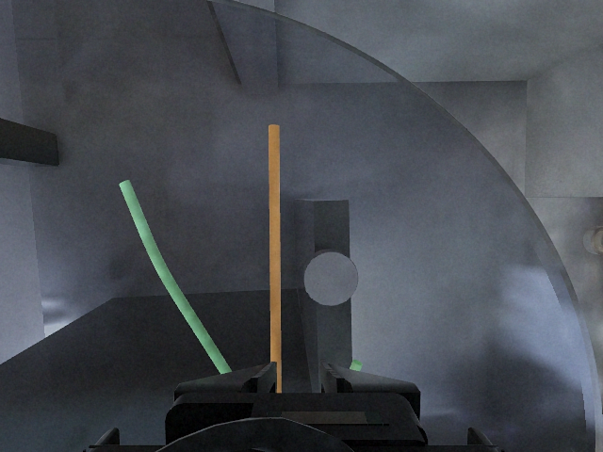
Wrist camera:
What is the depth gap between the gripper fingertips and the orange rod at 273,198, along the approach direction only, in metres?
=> 0.016
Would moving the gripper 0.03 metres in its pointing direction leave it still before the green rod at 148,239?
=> No
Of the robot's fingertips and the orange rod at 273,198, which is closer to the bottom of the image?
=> The robot's fingertips
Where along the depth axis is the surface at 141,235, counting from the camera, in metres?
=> 0.185
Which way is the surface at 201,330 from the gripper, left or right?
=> left
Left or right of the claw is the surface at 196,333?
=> left
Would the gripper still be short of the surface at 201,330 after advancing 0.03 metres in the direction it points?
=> No
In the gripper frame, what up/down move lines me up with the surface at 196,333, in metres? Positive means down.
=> -0.015
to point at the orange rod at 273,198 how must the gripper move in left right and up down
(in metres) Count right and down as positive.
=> -0.014, -0.093
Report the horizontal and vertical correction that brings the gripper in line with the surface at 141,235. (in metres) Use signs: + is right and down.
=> -0.088, -0.072
